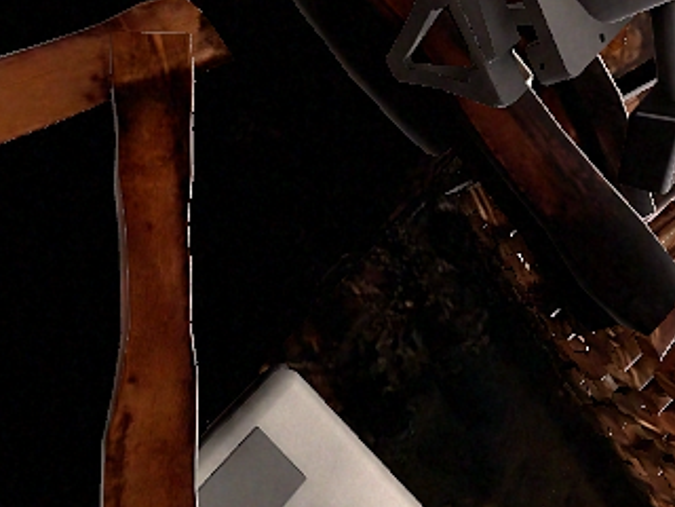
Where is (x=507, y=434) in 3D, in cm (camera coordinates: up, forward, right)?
(-50.0, 145.6, 46.7)

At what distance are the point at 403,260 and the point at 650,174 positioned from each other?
1170 mm

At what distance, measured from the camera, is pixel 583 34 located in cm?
21.5

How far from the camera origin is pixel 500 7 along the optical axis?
22.1 cm

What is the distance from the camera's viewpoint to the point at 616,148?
52.5 cm

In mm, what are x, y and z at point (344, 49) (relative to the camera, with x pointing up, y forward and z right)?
(189, 476, 5)

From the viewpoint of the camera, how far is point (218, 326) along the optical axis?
41.6 centimetres

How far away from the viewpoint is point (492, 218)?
50.10 inches

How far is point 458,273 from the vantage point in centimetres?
149.3

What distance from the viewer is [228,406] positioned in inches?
44.24

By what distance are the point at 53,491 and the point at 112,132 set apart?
27.5cm

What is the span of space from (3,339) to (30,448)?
8.0cm

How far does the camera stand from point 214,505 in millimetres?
953

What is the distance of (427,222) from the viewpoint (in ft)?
4.835

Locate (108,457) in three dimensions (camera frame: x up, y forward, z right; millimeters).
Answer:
(-135, 335, -153)
